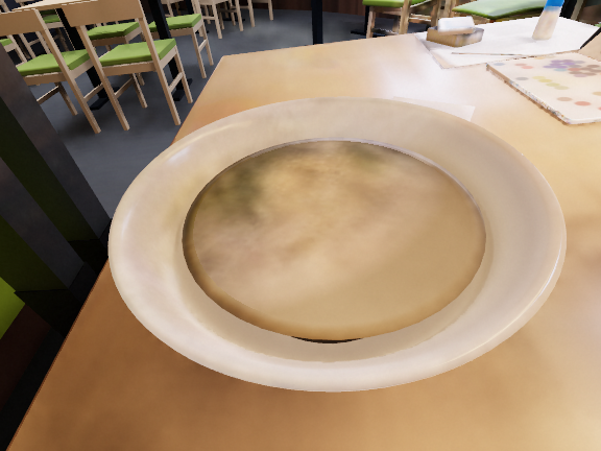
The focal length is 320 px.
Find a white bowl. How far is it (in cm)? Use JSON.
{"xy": [394, 214], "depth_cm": 15.9}
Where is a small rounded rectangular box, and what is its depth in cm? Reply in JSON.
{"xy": [460, 25], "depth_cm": 54.9}
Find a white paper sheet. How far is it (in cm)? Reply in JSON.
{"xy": [517, 36], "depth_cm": 56.7}
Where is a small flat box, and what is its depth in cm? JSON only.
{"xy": [457, 43], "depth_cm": 54.9}
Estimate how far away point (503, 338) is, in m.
0.09
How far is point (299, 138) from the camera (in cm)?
23.2
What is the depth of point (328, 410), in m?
0.17
